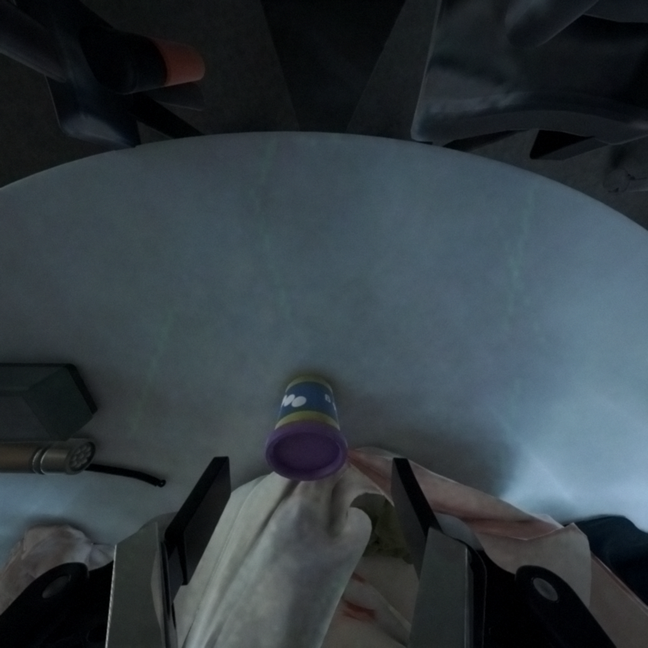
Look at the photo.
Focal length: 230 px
If I'm looking through this camera, how far away is the blue yellow container @ (x=319, y=397)?
1. 15.7 cm
2. 7.8 cm
3. 3.9 cm

1

What's the front-to-back distance from point (x=371, y=250) to point (x=540, y=497), relative to the camera?
1. 12.1 cm
2. 7.3 cm
3. 20.3 cm

1

Has point (x=449, y=236) got more than 6 cm of space between it and the camera?
1. No
2. Yes

2

Is point (x=629, y=299) nearer to the point the photo was taken from than point (x=578, y=23)?
1. Yes
2. No

2

Estimate how far from the lens point (x=619, y=628) is.
1. 9.4 cm
2. 74.6 cm
3. 37.4 cm
4. 18.8 cm

4

